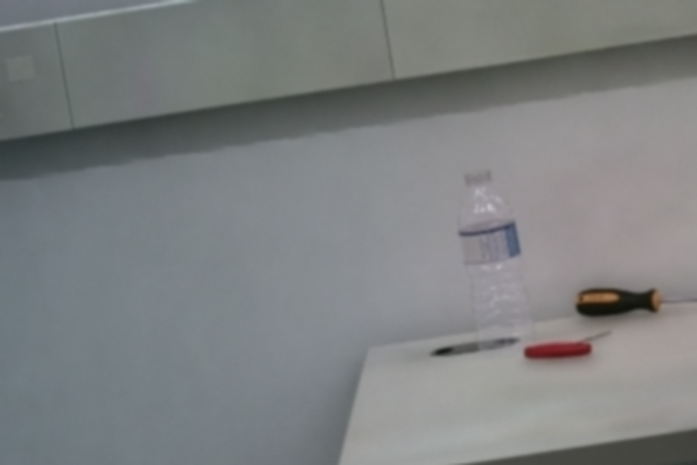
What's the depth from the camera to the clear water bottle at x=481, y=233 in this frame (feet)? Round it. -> 15 feet.
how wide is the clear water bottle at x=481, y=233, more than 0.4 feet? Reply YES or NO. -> NO.
